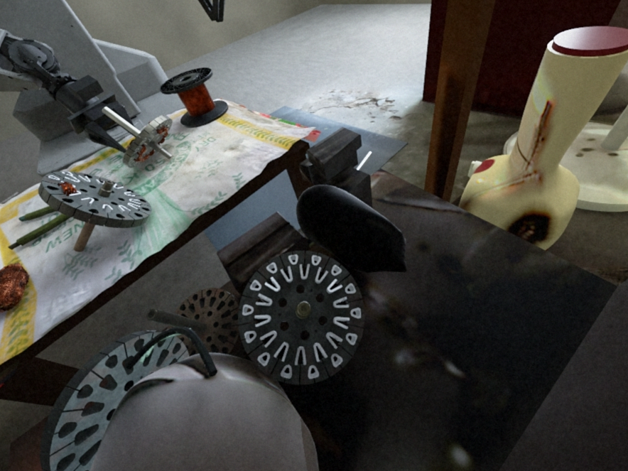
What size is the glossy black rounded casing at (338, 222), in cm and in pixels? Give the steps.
Physical span ≈ 16.5 cm
Edges: (300, 196), (406, 269)
Apparent span = √((406 − 300)² + (269 − 196)²) = 129 px
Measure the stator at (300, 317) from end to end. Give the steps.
Physical span ≈ 12.4 cm
Edges: (238, 317), (364, 317)
Apparent span = 364 − 238 = 126 px
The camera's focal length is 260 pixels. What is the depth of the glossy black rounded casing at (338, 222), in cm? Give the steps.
Depth = focal length × physical span ÷ apparent span = 260 × 16.5 ÷ 129 = 33.3 cm
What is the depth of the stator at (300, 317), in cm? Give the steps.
Depth = focal length × physical span ÷ apparent span = 260 × 12.4 ÷ 126 = 25.6 cm
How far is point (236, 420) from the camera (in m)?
0.19
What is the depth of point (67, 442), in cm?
20.9
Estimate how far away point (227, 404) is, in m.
0.20
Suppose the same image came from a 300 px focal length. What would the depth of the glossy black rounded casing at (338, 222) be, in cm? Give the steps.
Depth = focal length × physical span ÷ apparent span = 300 × 16.5 ÷ 129 = 38.4 cm
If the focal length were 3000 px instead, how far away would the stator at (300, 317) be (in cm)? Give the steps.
Depth = focal length × physical span ÷ apparent span = 3000 × 12.4 ÷ 126 = 295.2 cm
